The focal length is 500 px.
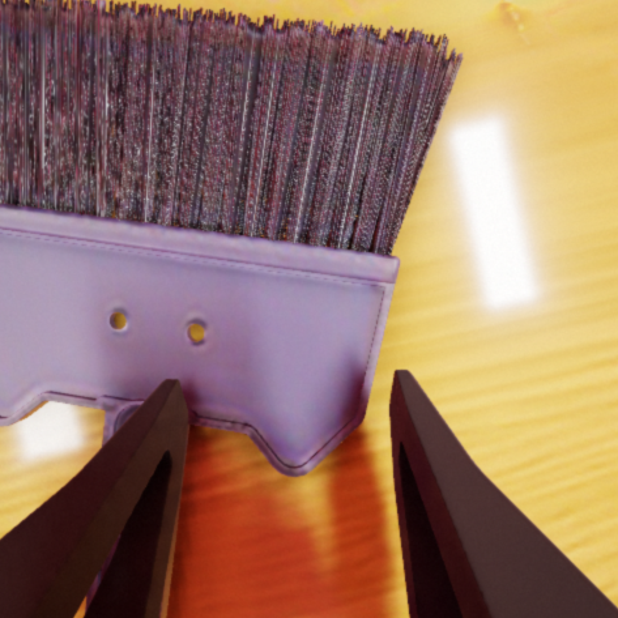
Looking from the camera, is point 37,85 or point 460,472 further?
point 37,85

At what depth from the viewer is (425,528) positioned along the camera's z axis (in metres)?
0.097

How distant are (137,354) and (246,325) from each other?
36 mm

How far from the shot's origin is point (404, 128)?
0.463ft

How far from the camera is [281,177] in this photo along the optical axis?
147 mm

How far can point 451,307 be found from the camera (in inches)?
6.09

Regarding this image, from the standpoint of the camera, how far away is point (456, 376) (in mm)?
156

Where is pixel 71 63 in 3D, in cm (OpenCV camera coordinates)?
(-7.2, -7.4, 15.2)

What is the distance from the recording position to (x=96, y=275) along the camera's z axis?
159mm

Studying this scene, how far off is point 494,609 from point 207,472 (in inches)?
5.02

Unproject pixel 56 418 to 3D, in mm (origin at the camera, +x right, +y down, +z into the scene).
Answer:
(-86, 37, 173)

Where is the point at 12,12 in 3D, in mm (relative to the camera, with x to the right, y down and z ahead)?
(-89, -89, 151)

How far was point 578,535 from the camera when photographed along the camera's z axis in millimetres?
156

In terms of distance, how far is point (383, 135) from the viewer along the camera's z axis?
0.469ft

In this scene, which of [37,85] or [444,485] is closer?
[444,485]

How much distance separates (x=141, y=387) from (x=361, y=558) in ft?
0.298

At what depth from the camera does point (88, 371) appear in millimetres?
161

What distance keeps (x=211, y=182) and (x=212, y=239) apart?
0.017m

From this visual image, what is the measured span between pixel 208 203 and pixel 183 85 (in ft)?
0.114

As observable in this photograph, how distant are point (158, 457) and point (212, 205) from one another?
7.9cm

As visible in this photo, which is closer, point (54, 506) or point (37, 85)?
point (54, 506)
